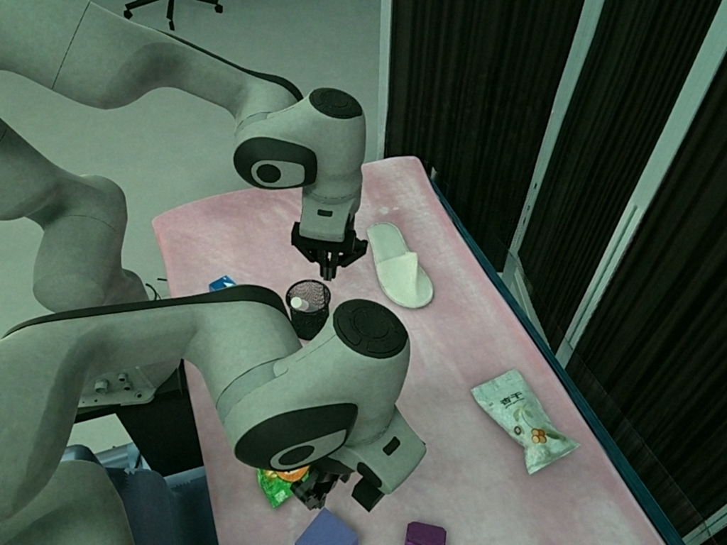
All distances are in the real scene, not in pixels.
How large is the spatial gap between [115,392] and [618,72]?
4.164ft

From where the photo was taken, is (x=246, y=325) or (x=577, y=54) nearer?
(x=246, y=325)

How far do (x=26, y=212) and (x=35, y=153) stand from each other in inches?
3.18

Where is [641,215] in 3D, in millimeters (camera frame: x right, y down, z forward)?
(573, -118, 1194)

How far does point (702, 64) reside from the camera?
0.972 metres

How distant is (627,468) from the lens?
3.346ft

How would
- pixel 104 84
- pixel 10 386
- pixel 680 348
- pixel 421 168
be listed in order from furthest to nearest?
1. pixel 421 168
2. pixel 680 348
3. pixel 104 84
4. pixel 10 386

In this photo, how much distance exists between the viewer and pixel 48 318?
1.425ft

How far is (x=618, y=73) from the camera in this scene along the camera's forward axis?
1.321m

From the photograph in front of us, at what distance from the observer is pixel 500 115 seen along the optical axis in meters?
1.659

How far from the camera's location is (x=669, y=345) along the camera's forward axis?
1.253m

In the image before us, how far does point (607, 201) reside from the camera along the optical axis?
1.367 m

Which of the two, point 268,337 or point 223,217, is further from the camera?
point 223,217

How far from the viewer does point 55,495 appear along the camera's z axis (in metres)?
0.567

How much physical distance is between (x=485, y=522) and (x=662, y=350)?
611 mm

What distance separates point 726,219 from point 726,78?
0.244 meters

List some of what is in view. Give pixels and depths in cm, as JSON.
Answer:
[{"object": "snack bag", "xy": [498, 403], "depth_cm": 107.0}, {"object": "white slipper", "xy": [395, 284], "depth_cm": 127.9}]

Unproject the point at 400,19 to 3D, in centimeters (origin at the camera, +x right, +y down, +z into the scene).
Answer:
(9.2, -62.8, 143.6)
